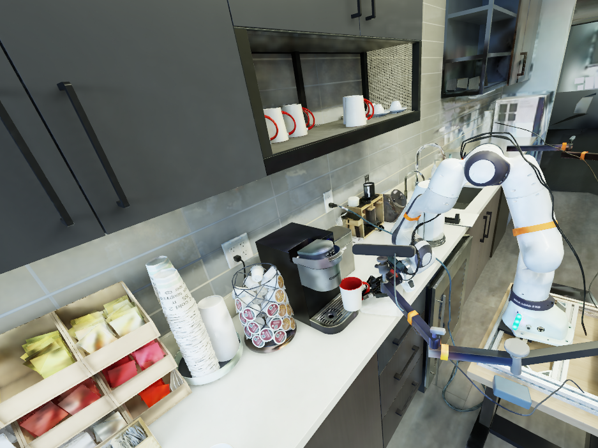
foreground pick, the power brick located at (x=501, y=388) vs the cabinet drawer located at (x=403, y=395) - The power brick
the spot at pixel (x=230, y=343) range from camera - 101 centimetres
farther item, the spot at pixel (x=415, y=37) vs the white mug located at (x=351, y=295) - The spot at pixel (x=415, y=37)
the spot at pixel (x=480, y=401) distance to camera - 146 centimetres
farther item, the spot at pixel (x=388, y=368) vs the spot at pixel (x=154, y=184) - The spot at pixel (x=388, y=368)
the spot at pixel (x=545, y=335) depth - 88 centimetres
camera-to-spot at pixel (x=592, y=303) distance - 99 centimetres
